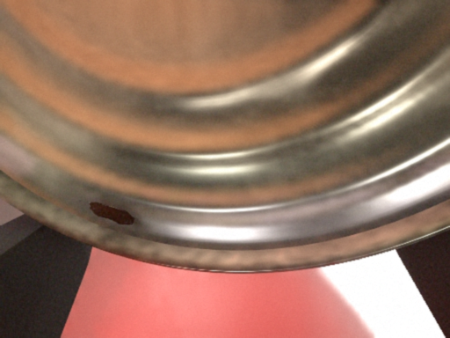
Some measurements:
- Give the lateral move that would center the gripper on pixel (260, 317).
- Right by 18 mm
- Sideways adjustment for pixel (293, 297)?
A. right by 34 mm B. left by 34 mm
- A. right by 34 mm
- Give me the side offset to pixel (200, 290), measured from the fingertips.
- Left by 15 mm
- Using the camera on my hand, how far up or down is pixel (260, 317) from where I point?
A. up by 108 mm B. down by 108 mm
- B. down by 108 mm
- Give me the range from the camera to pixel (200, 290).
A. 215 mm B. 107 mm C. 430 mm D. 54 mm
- A. 215 mm
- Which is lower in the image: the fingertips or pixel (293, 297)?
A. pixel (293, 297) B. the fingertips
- A. pixel (293, 297)
